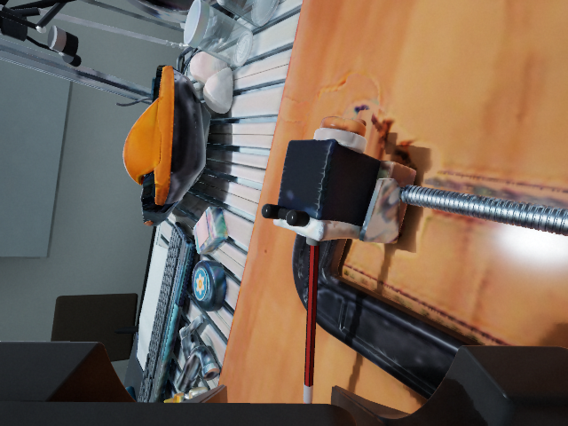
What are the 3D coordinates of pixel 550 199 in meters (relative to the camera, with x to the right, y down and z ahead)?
(0.143, -0.007, 0.155)

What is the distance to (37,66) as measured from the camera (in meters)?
0.519

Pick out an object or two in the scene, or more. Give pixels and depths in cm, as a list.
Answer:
- small box (209, 240): 43.6 cm
- black keyboard (180, 254): 51.6 cm
- silver metal fitting (189, 377): 44.7 cm
- red pencil (311, 333): 20.0 cm
- clear jar (230, 32): 41.3 cm

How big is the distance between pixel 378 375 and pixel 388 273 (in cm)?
7.8

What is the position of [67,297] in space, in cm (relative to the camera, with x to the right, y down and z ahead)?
(-106.5, 41.6, 142.3)

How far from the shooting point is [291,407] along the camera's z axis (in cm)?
3.6

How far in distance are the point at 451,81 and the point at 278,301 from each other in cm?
25.7

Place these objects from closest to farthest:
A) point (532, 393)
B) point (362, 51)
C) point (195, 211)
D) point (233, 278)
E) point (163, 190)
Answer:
point (532, 393)
point (362, 51)
point (163, 190)
point (233, 278)
point (195, 211)

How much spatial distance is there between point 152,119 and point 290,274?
0.287 m

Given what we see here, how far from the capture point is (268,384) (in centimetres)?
32.2

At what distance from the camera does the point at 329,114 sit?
0.292 m

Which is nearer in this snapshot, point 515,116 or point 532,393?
point 532,393

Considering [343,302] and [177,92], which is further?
[177,92]

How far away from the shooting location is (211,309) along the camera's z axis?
1.387 feet

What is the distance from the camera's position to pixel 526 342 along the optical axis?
0.157 meters

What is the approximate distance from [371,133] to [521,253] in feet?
0.455

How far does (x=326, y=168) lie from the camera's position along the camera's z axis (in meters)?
0.170

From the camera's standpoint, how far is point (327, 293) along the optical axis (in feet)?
0.813
